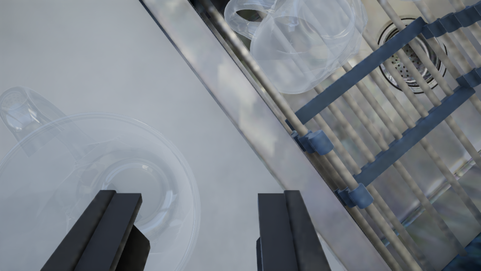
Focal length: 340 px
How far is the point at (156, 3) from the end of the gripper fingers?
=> 0.166 meters
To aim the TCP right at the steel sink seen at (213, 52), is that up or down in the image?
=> up
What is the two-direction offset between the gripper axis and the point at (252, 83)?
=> right 0.022 meters, down 0.024 meters
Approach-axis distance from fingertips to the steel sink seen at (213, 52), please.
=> 0.142 meters
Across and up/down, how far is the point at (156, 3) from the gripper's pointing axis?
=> left 0.042 meters, up 0.044 meters
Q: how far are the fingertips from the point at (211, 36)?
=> 0.150 meters
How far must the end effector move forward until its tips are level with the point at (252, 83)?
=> 0.194 meters
